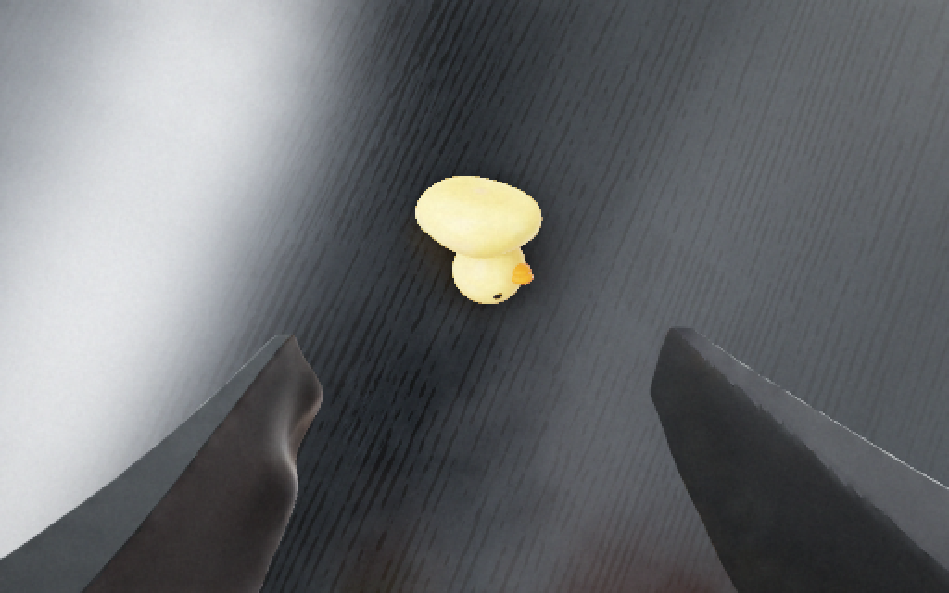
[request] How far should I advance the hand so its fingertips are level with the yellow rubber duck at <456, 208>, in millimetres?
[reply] 65 millimetres
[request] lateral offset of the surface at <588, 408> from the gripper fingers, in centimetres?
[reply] right 4.8 centimetres
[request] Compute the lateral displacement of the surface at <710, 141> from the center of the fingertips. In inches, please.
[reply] right 4.2 inches
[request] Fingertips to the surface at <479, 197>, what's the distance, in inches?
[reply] 2.9 inches
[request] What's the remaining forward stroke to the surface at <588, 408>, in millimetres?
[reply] 51 millimetres
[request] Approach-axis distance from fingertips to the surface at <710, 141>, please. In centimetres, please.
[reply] 13.0 centimetres
